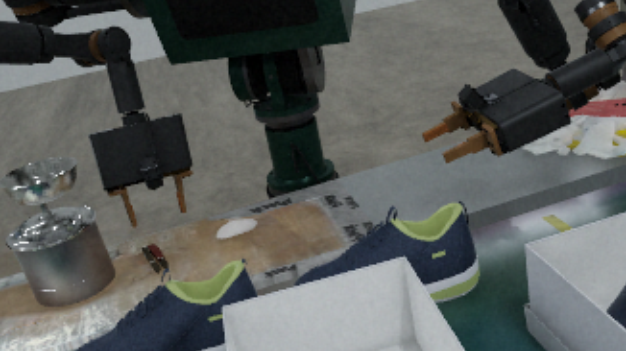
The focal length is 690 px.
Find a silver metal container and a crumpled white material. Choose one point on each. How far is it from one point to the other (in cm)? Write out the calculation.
Silver metal container: pixel (56, 263), depth ≈ 99.8 cm
Crumpled white material: pixel (611, 152), depth ≈ 118.0 cm
Difference across the image ≈ 88.4 cm
Depth difference = 118.0 - 99.8 = 18.2 cm
Total distance = √(difference across the image² + depth difference²) = √(88.4² + 18.2²) = 90.3 cm
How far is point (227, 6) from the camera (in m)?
1.105
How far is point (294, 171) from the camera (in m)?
1.301
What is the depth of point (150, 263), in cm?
108.6
